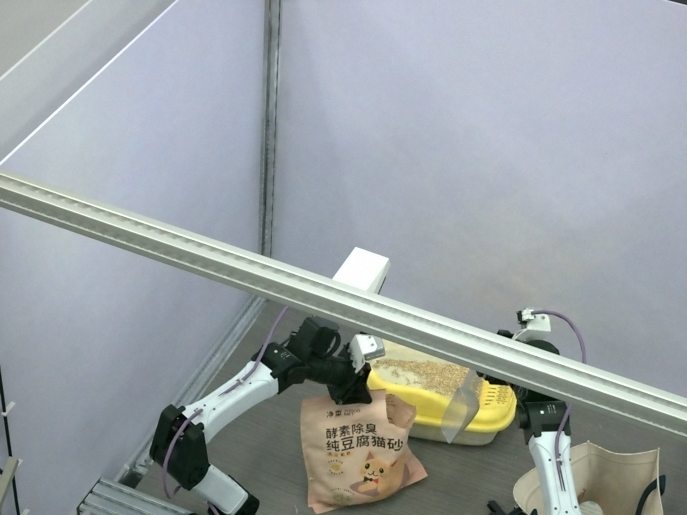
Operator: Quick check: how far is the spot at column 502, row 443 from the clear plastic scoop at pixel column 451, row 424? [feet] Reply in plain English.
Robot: They're about 1.2 ft apart.
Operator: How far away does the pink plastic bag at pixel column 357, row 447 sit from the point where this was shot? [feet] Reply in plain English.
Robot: I'd say 9.4 ft.
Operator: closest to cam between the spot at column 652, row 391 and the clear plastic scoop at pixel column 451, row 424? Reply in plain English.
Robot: Going with the spot at column 652, row 391.
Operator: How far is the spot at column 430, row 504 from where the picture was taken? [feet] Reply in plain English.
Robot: About 9.7 ft.
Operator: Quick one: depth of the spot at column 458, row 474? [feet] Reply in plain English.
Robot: Estimated at 10.0 ft.
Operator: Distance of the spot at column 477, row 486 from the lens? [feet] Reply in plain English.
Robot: I'd say 9.9 ft.
